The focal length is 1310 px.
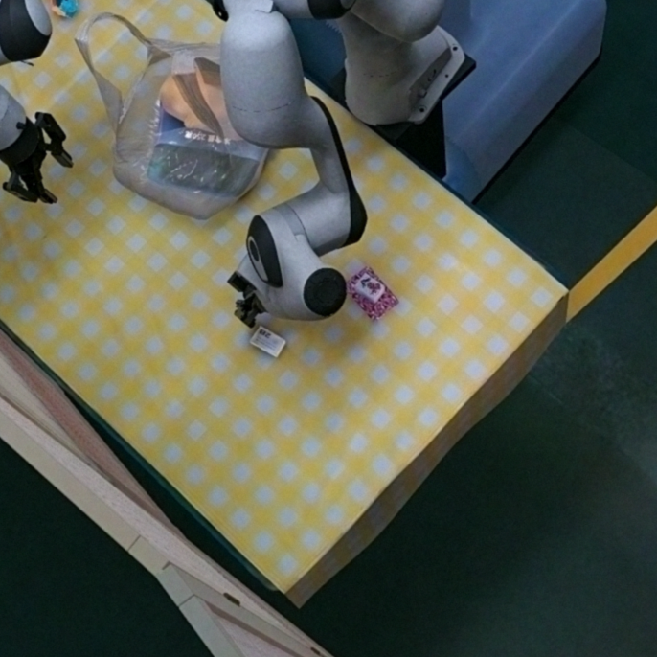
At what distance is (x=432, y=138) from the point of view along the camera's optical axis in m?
2.459

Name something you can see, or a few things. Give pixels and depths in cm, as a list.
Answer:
- pink patterned card (375, 309): 220.7 cm
- translucent plastic bag (214, 158): 218.5 cm

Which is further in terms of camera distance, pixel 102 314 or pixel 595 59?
pixel 595 59

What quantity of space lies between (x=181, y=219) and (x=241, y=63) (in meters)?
0.657

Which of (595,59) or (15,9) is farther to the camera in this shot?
(595,59)

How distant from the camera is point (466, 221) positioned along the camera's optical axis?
224.4 centimetres

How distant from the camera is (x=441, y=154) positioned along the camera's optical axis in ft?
8.366

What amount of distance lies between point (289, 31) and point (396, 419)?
0.711m

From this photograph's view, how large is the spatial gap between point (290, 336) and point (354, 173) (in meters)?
0.316

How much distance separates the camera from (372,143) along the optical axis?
91.13 inches

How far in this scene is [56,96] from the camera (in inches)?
95.32

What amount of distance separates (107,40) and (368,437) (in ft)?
3.001

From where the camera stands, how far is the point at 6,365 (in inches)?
85.64

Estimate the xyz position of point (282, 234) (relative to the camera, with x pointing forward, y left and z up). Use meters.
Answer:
(1.889, 0.067, 0.136)

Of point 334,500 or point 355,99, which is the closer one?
point 334,500

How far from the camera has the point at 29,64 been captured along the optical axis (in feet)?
8.037

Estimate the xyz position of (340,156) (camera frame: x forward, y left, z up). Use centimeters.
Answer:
(186.4, -1.7, 24.3)

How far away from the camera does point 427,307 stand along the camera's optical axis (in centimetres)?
220.0
